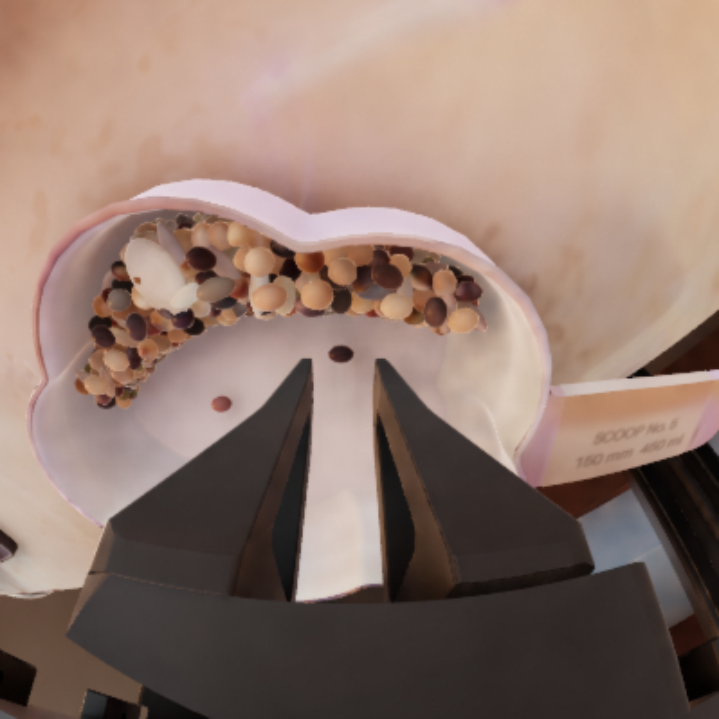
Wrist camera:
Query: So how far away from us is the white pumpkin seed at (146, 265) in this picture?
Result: Approx. 86mm.
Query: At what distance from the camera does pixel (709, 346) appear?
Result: Approx. 1011mm.
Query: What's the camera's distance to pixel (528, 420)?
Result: Approx. 97mm.
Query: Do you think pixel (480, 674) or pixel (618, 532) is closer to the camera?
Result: Pixel (480, 674).
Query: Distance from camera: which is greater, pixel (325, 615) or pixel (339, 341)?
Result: Pixel (339, 341).
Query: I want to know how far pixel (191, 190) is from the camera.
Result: Approx. 75mm.
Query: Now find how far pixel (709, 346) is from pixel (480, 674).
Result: Approx. 1441mm.
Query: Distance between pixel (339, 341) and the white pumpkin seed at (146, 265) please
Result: Approx. 58mm.
